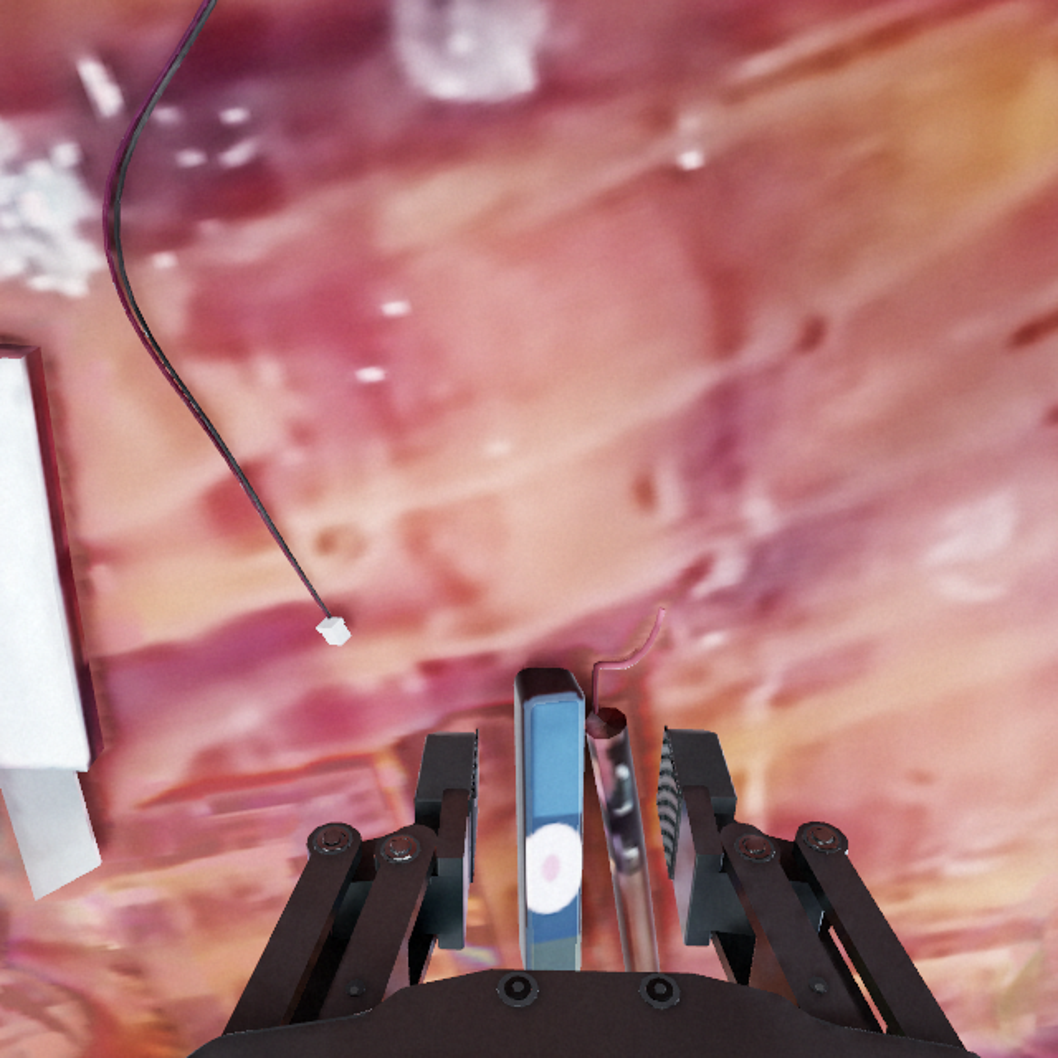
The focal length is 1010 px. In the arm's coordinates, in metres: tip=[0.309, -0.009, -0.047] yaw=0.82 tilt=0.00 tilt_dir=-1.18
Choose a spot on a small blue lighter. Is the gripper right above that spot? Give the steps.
Small blue lighter: pixel (549, 815)
Where the gripper would land: (566, 695)
Offset right in the image ≈ -0.003 m
Offset up in the image ≈ -0.027 m
Image right, in the arm's axes = (cos(yaw), sin(yaw)) = (cos(0.82), sin(0.82)) = (0.682, 0.731)
Image up, in the arm's axes = (-sin(yaw), cos(yaw)) = (-0.731, 0.682)
Move = offset right × image right + offset up × image up = -0.003 × (0.682, 0.731) + (-0.027) × (-0.731, 0.682) = (0.018, -0.021) m
New position = tip + move = (0.309, -0.009) + (0.018, -0.021) = (0.327, -0.030) m
Length of the move = √(0.018² + (-0.021)²) = 0.028 m
Lined up (within 0.02 m)? 0.028 ≥ 0.02, so no
